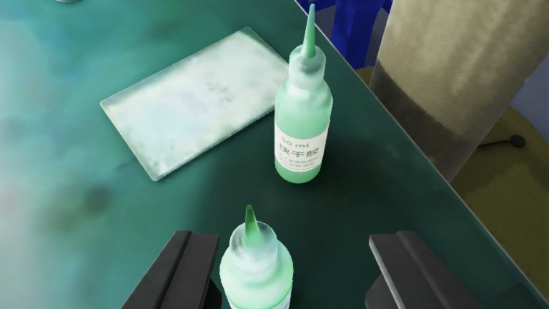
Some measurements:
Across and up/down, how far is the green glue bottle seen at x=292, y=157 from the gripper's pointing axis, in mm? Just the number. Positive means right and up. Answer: [7, -13]
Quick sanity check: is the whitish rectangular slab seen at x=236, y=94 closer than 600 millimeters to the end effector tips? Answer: yes
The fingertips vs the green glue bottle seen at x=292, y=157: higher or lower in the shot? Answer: lower
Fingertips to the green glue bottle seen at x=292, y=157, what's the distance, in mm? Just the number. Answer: 163
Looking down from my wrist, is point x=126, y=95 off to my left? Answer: yes
